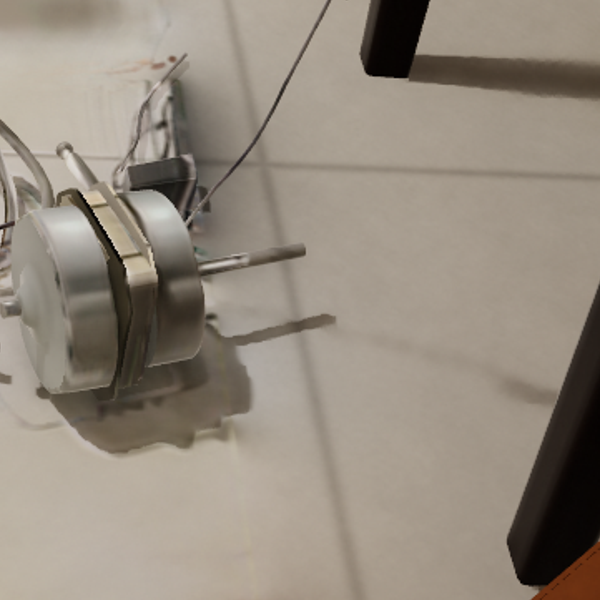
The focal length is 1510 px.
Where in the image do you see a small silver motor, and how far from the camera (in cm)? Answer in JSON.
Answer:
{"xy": [105, 276], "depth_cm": 71.7}

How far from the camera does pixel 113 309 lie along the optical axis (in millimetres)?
717

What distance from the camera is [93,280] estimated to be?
0.715m

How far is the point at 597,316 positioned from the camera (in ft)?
2.073

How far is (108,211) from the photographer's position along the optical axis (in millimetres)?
748

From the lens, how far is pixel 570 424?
2.165ft

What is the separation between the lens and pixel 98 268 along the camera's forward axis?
0.716 metres

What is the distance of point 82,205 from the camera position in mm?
742

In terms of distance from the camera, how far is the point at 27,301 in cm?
73.3
